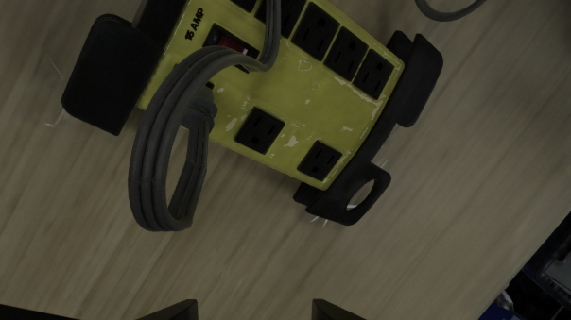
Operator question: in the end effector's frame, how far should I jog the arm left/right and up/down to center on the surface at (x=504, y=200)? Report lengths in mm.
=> right 294, down 48
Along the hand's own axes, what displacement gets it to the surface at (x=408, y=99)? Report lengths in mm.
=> right 114, up 76, forward 167
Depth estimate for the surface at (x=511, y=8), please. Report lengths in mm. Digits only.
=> 339
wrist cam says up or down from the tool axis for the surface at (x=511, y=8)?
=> up
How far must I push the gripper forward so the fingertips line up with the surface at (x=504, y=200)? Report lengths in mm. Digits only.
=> 310
